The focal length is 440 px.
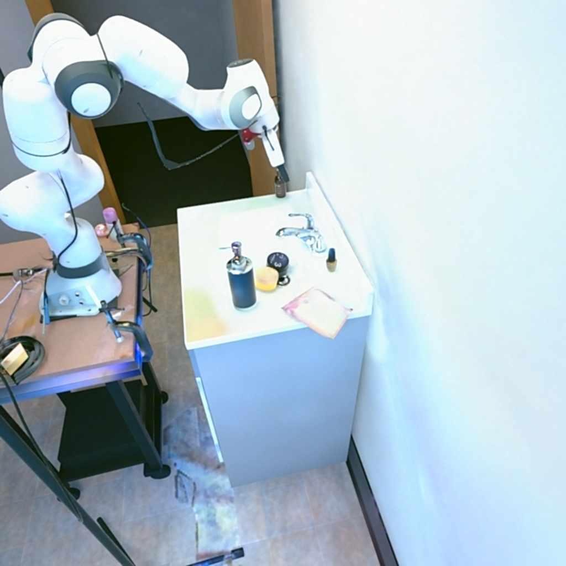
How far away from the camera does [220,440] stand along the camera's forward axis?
1418mm

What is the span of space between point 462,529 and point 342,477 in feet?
2.942

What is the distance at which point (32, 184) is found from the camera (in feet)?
3.243

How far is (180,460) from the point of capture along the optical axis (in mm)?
1767

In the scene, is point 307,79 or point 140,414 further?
point 140,414

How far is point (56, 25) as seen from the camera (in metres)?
0.816

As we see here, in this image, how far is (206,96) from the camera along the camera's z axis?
1.121 m

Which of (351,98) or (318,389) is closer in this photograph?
(351,98)

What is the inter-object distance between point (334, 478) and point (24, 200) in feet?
4.570

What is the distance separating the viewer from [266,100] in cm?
116.4

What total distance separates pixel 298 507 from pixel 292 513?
0.031m

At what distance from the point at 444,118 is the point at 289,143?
121.3 centimetres

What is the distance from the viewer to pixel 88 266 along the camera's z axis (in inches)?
45.56

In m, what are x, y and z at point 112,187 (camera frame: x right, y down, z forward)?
(-1.081, -0.608, 2.813)

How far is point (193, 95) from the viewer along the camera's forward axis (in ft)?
3.642

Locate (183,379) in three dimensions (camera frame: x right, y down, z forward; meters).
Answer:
(-0.459, 0.447, 2.054)

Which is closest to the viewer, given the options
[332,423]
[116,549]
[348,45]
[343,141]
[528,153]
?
[528,153]
